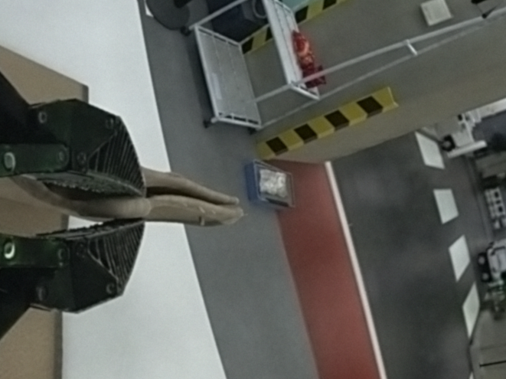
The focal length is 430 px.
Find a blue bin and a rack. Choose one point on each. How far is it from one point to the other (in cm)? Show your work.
Blue bin: at (261, 187), depth ≈ 212.5 cm
Rack: at (223, 87), depth ≈ 207.4 cm
Offset across the image ≈ 54.2 cm
Depth offset = 212.5 − 207.4 = 5.1 cm
Total distance = √(offset across the image² + depth offset²) = √(54.2² + 5.1²) = 54.4 cm
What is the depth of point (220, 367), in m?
0.56
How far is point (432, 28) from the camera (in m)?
1.79
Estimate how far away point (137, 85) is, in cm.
57.6
